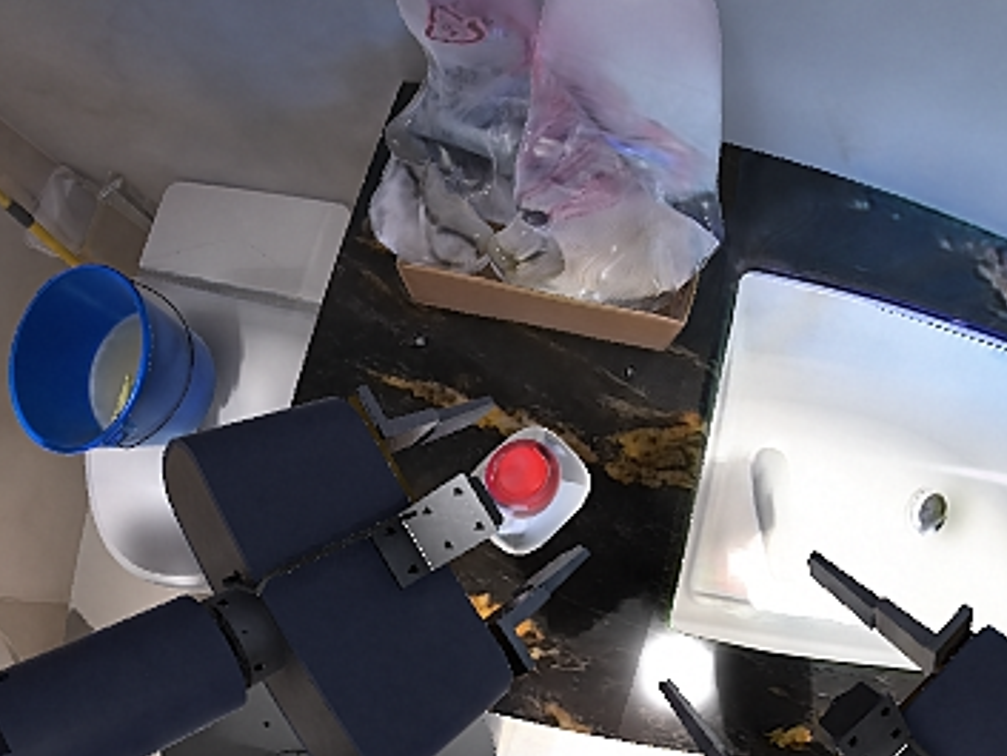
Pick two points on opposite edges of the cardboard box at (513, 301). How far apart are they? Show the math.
Real span ~ 24.1 cm
Opposite edges: (410, 296), (689, 311)
Apparent span = sqrt((689 - 410)**2 + (311 - 296)**2) = 279 px
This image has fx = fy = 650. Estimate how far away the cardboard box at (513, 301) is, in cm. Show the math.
Distance from the camera = focal length * real span / apparent span = 650 * 24.1 / 279 = 56.1 cm
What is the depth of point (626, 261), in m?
0.504
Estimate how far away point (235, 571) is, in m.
0.222
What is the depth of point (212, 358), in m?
0.988
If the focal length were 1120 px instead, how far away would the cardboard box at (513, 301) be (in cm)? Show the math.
Distance from the camera = focal length * real span / apparent span = 1120 * 24.1 / 279 = 96.7 cm
